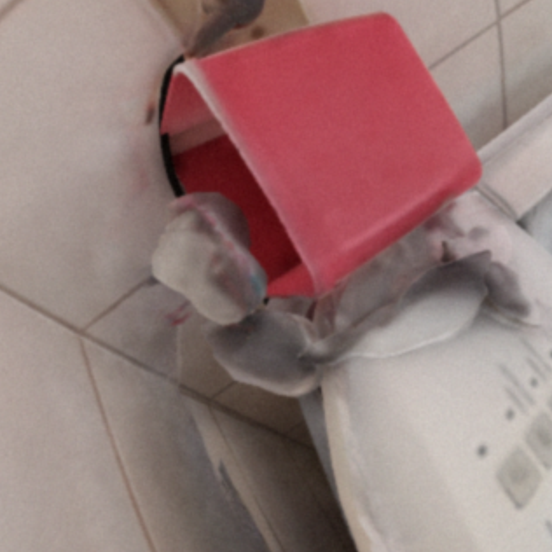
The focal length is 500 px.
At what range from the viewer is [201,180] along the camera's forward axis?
0.311 meters

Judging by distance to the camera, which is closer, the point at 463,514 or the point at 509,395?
the point at 463,514

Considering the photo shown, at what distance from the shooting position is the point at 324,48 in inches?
8.03

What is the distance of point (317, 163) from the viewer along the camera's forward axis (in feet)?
0.643

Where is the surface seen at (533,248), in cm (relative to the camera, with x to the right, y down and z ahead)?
(14.2, -1.4, 24.8)

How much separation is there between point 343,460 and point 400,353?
50mm

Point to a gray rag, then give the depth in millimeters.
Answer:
(217, 276), 215 millimeters

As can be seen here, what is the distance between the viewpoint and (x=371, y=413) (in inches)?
7.14

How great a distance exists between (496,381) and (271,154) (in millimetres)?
130

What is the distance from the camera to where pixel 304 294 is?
214 mm

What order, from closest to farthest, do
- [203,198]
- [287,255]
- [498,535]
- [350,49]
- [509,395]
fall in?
[498,535], [509,395], [350,49], [203,198], [287,255]

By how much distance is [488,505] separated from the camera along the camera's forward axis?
6.03 inches

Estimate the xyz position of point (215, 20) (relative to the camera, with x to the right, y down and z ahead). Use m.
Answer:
(-0.029, -0.130, 0.229)

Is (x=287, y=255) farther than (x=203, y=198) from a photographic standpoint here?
Yes

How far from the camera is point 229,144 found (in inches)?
12.41

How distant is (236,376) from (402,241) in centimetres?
10.6

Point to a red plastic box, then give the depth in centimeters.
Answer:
(379,140), 20.8 centimeters

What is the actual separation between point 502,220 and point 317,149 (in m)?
0.132

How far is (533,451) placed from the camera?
0.548ft
